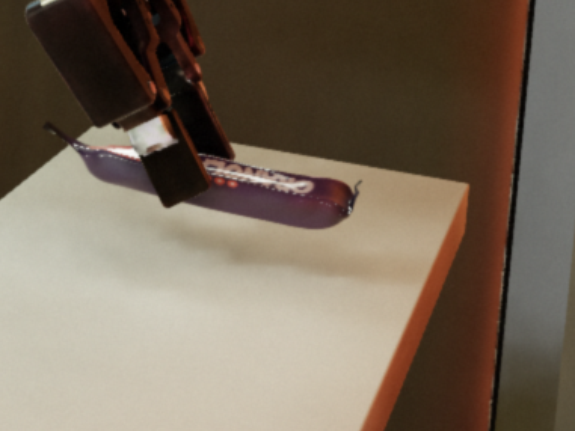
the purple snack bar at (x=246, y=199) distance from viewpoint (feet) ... 3
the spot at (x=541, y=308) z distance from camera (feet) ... 6
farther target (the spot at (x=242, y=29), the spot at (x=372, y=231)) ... spot at (x=242, y=29)
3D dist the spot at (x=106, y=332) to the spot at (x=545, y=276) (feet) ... 3
